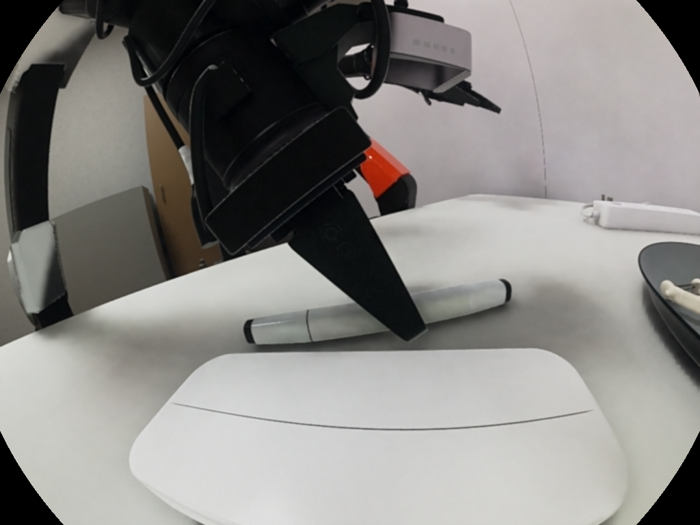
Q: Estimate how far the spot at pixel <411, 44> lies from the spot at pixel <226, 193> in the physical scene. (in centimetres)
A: around 37.2 centimeters
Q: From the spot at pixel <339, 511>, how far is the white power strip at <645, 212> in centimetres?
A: around 45.0 centimeters
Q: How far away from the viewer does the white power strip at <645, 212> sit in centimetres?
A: around 19.8 centimeters
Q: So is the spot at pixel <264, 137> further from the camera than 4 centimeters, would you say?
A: yep
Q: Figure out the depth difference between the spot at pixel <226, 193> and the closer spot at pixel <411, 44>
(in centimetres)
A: around 30.0 centimeters
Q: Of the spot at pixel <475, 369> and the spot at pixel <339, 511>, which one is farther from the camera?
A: the spot at pixel <475, 369>
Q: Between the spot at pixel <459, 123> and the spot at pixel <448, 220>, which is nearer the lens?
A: the spot at pixel <448, 220>
